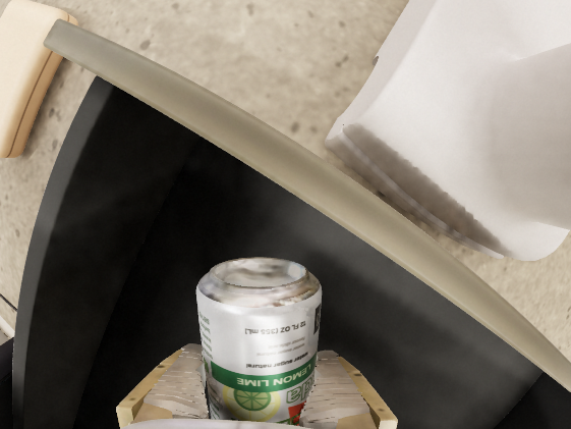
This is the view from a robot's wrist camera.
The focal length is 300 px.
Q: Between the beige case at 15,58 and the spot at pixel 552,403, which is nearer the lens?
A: It's the spot at pixel 552,403.
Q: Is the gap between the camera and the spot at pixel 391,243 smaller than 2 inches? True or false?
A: False
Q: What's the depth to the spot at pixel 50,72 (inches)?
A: It's 17.8 inches away.
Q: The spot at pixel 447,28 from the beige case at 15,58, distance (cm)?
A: Around 77.0 centimeters, point to point.
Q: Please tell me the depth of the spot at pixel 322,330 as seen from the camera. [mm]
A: 249 millimeters, roughly.
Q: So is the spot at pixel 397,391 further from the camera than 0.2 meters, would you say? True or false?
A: True
